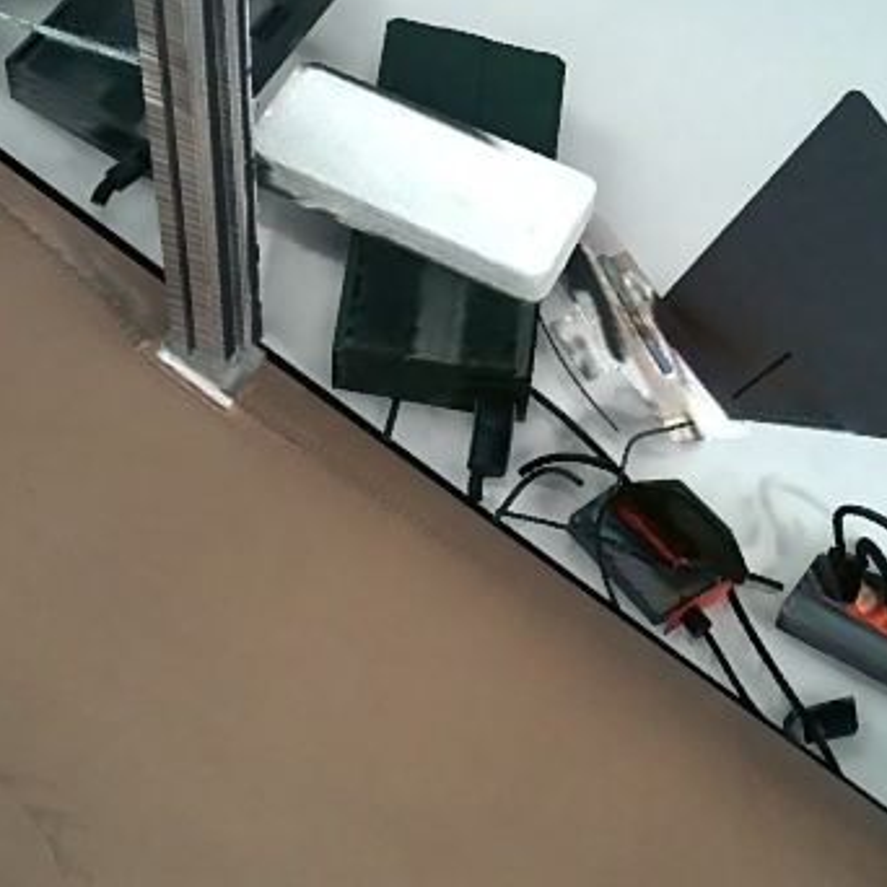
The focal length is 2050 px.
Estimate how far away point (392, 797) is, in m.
1.158
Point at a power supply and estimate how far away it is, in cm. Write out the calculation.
Pixel: (488, 348)
Opposite edges: (340, 307), (536, 343)
Apparent size = √((536 - 340)² + (343 - 307)²) = 199 px
True size ≈ 12.6 cm
Depth = focal length × true size / apparent size = 2050 × 12.6 / 199 = 129.8 cm
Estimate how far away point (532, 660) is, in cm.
121.4
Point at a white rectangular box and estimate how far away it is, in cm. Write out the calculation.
Pixel: (437, 206)
Opposite edges: (265, 111), (572, 246)
Apparent size = √((572 - 265)² + (246 - 111)²) = 335 px
True size ≈ 22.3 cm
Depth = focal length × true size / apparent size = 2050 × 22.3 / 335 = 136.5 cm
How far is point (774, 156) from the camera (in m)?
1.467
